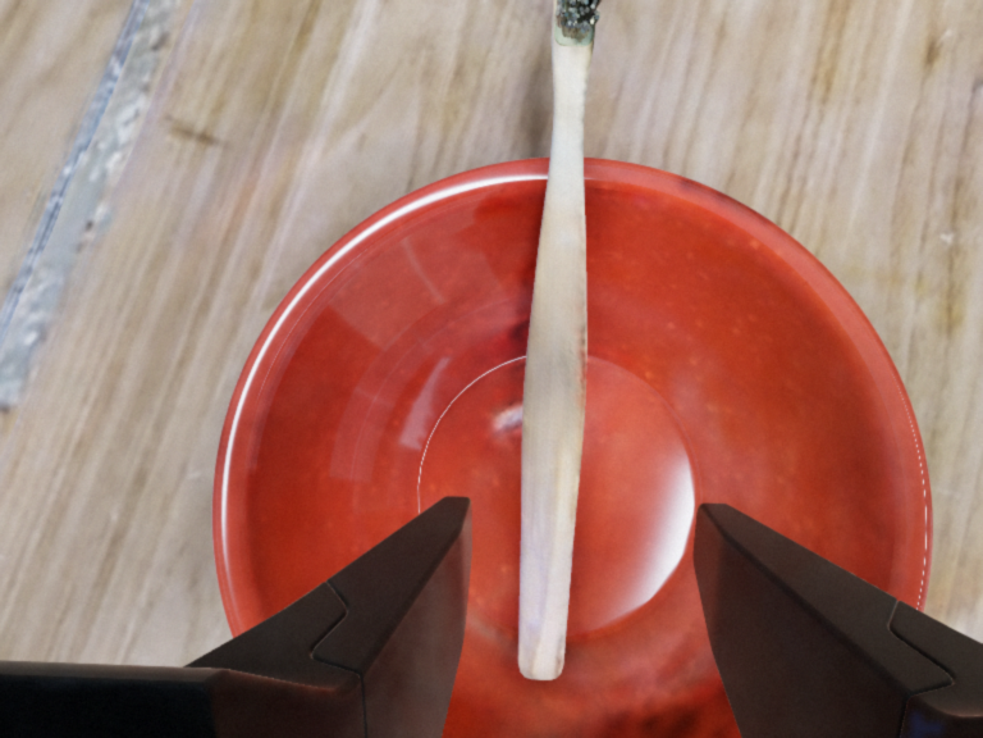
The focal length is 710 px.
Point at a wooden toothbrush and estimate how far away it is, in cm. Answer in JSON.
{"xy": [551, 538], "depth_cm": 18.6}
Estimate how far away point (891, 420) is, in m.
0.160
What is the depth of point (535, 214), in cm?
18.8
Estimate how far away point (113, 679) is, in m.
0.037
